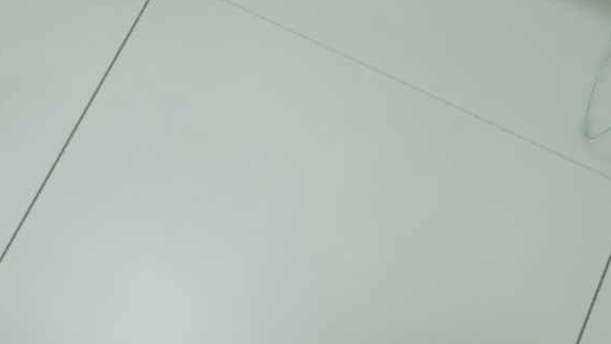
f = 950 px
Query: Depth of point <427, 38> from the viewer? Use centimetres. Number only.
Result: 112.6
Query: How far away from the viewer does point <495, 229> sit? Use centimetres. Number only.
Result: 107.3
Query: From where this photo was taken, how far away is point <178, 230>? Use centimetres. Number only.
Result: 103.8
